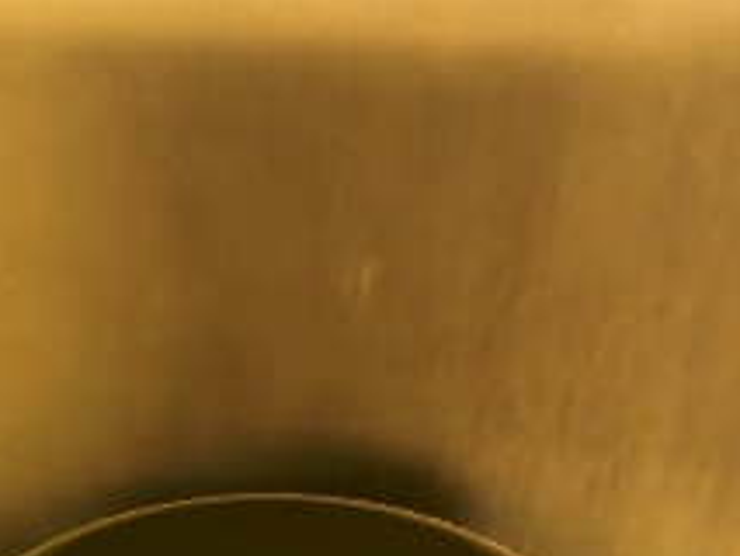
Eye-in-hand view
Input: If I'm looking through this camera, how far away is pixel <5, 533>, in mm? Just the number.
Output: 179
Input: Tell me the distance from the viewpoint to pixel <366, 477>. I need it in mm. Just the number.
Output: 180
Input: Estimate the distance between the camera and pixel <554, 50>. I need it in mm. Just the number.
Output: 164
Input: So how far away from us is pixel <140, 450> in this picture, in mm? Just the number.
Output: 176
